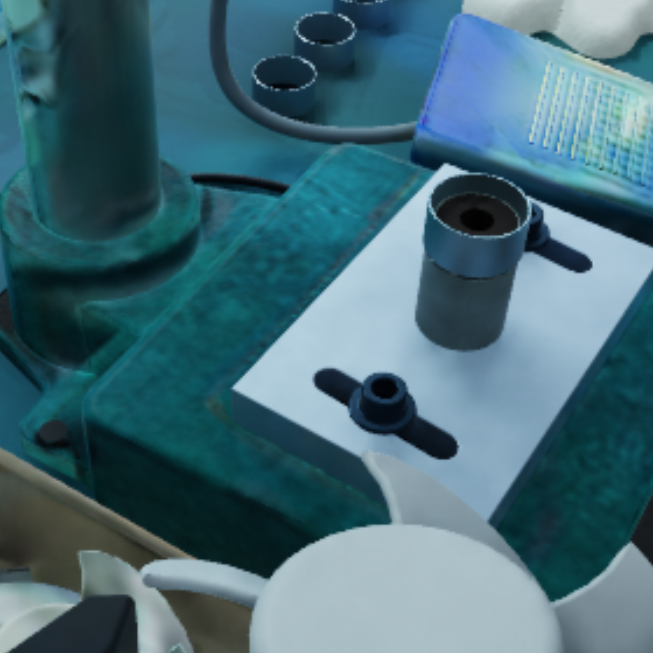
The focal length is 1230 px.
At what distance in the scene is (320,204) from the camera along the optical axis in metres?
0.329

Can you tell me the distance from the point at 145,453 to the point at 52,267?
0.059 meters

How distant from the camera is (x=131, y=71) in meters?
0.277

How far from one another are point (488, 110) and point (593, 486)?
149 mm

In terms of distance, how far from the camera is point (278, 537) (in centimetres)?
26.5

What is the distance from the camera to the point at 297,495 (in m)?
0.260

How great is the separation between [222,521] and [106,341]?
0.209ft

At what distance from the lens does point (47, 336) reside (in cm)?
31.9

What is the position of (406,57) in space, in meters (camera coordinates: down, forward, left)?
(-0.098, 0.452, -0.029)

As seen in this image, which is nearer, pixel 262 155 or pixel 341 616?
pixel 341 616

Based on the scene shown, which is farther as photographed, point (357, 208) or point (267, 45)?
point (267, 45)

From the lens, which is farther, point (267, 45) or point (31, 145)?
point (267, 45)

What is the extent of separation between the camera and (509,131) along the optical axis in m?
0.372

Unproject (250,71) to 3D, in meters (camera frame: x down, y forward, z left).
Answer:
(-0.091, 0.441, 0.027)

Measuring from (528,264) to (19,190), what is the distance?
13.1 cm

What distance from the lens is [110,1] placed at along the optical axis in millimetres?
262

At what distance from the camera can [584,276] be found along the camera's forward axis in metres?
0.297
